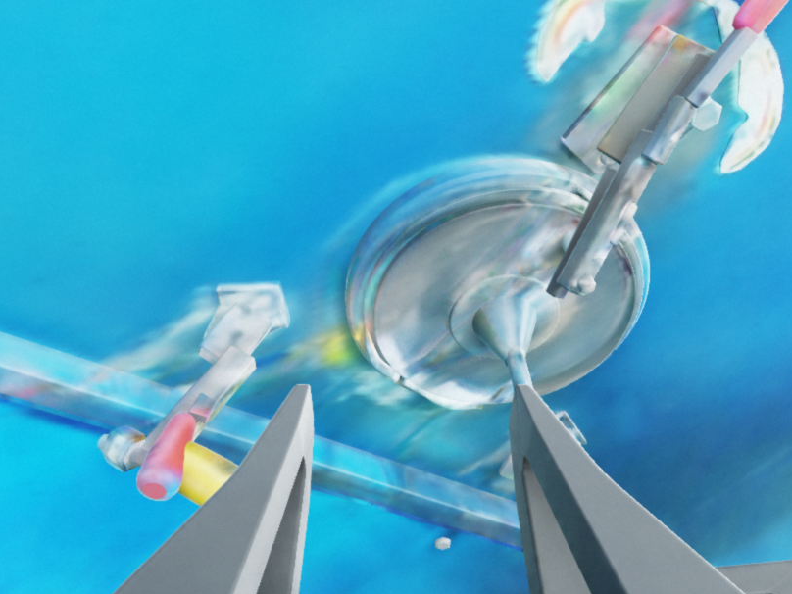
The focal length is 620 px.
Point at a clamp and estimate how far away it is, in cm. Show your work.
Pixel: (247, 320)
Endpoints: (208, 325), (287, 305)
Size in the image = √((287 − 208)² + (325 − 305)²) = 81 px
Physical size ≈ 4.1 cm
Depth = focal length × physical size / size in the image = 620 × 4.1 / 81 = 31.4 cm
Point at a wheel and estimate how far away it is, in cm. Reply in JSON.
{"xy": [367, 259], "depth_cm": 28.0}
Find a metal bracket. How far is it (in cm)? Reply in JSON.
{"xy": [654, 66], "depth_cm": 23.4}
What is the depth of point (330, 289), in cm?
30.4
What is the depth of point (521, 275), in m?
0.279
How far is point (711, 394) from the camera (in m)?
0.361
